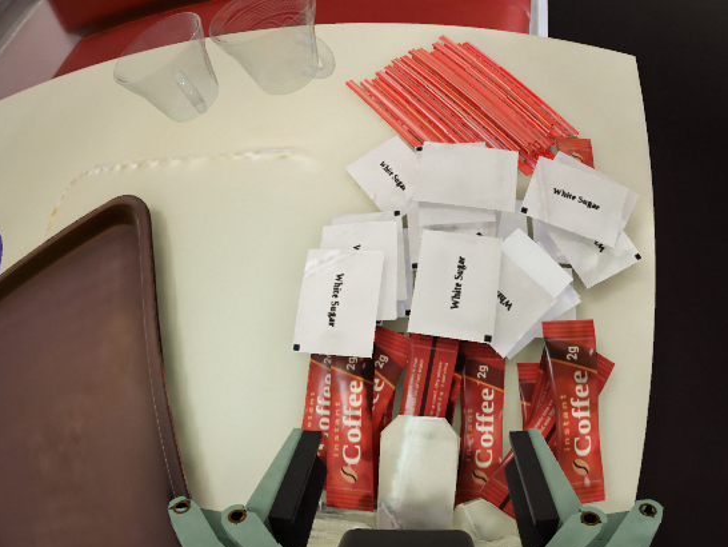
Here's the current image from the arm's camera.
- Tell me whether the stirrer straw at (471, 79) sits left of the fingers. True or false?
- false
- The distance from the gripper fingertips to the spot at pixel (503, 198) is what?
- Roughly 13.7 centimetres.
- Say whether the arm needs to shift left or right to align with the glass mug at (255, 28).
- Left for the glass mug at (255, 28).
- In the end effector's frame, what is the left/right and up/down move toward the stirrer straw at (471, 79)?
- You'd move 4.0 centimetres right and 18.2 centimetres up.
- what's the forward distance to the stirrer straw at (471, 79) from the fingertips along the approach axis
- Looks like 17.9 centimetres.
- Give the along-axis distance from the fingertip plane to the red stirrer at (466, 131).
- Estimated 14.9 centimetres.
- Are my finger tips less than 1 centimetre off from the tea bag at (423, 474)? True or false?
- false
